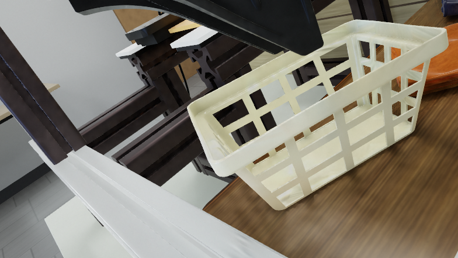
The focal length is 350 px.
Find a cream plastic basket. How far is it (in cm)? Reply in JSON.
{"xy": [290, 172], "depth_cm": 24.7}
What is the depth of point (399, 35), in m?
0.231
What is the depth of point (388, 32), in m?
0.240
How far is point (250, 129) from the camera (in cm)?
37.4
